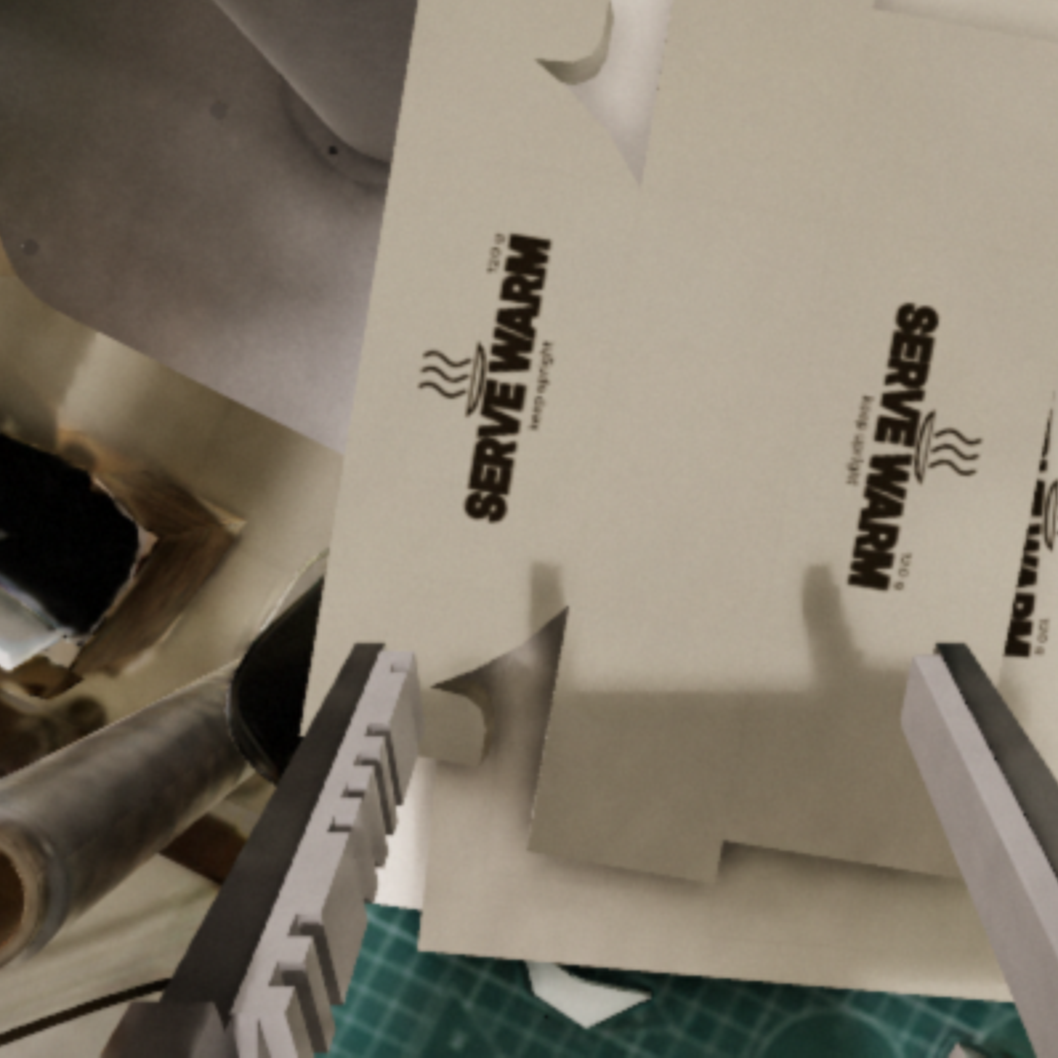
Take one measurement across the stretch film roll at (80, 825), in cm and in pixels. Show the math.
True size ~ 10.3 cm
Edges: (46, 757), (113, 890)
Apparent size = sqrt((113 - 46)**2 + (890 - 757)**2) = 149 px
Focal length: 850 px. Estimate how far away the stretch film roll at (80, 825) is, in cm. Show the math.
Depth = focal length * true size / apparent size = 850 * 10.3 / 149 = 58.8 cm
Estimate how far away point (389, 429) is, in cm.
21.8
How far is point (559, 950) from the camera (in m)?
0.235
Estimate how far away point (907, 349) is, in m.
0.217
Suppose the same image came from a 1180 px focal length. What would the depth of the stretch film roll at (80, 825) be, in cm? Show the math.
Depth = focal length * true size / apparent size = 1180 * 10.3 / 149 = 81.6 cm
